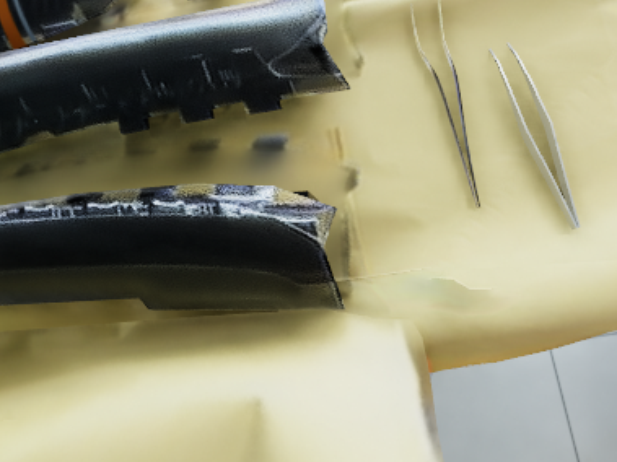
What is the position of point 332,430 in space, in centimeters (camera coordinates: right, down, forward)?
(1.3, 8.6, 20.0)

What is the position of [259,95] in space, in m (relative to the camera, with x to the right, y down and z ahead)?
(-0.021, -0.065, 0.213)

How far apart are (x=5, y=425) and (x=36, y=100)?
0.512 feet

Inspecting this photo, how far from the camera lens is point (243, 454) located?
0.662ft

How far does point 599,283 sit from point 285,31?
17.6cm

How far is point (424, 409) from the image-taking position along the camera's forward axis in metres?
0.201

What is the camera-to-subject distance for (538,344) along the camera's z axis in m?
0.197

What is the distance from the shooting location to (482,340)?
0.207m

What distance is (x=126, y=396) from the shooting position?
23.0 centimetres

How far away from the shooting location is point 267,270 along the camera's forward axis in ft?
0.649

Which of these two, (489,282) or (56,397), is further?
(56,397)

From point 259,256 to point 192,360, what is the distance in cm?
7.2

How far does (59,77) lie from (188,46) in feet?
0.214

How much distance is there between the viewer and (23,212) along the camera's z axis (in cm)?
21.3

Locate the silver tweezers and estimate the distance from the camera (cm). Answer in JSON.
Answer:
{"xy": [565, 205], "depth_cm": 18.5}

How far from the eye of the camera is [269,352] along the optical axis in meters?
0.226
